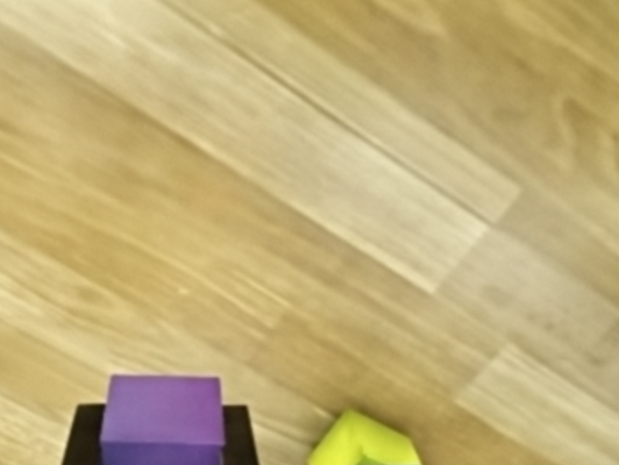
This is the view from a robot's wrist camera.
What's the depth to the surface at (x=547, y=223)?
approx. 239mm

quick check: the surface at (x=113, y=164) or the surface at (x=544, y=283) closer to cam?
the surface at (x=113, y=164)

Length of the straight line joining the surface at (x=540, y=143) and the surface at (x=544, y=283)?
approx. 46mm

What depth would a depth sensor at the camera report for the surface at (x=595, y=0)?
approx. 216mm

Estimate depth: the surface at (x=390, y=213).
approx. 229mm

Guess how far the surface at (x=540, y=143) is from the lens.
approx. 229mm

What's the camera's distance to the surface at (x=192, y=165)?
approx. 213mm

